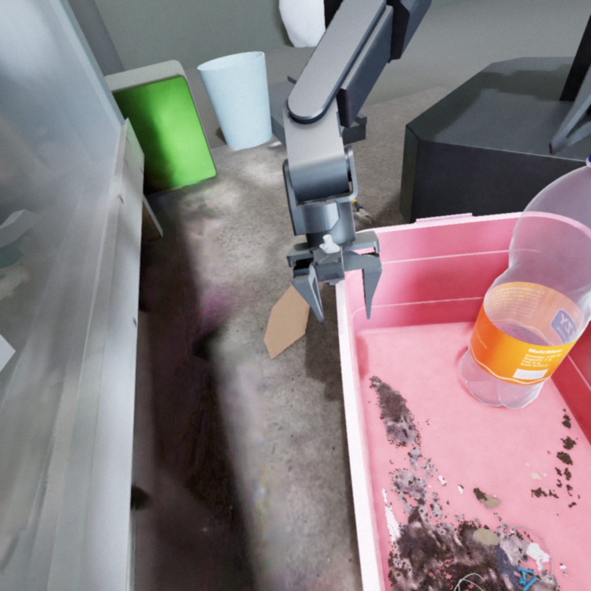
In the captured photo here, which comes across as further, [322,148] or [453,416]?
[453,416]

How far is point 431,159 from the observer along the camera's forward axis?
653 millimetres

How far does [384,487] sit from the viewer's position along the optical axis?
0.446m

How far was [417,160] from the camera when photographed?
67.3 cm

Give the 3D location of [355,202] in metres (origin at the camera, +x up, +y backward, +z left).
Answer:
(0.267, -0.948, -0.172)

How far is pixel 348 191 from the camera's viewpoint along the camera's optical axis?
354mm

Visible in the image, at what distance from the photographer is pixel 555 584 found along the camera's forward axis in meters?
0.355

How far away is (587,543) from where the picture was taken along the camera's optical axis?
37.6 cm

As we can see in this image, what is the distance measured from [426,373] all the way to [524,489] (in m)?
0.191

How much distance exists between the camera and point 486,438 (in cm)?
47.0

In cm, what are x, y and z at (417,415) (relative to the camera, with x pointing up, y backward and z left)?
(-18.5, -50.7, -18.8)

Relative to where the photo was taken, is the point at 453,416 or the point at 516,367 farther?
the point at 453,416

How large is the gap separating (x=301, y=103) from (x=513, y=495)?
0.531m

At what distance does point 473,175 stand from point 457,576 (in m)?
0.615

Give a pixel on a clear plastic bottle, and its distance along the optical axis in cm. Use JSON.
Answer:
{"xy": [525, 316], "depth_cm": 36.0}

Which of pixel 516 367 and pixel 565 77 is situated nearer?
pixel 516 367

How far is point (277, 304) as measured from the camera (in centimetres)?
72.3

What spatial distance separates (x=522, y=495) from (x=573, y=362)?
0.198m
